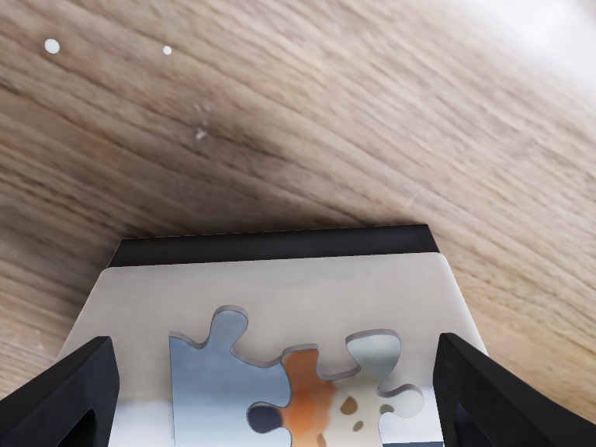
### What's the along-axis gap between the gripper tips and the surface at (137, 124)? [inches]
3.4 in

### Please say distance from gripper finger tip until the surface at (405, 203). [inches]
3.8 in

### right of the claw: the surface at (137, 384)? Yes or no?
no

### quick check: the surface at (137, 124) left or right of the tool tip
left

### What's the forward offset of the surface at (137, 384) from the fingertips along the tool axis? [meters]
0.011 m

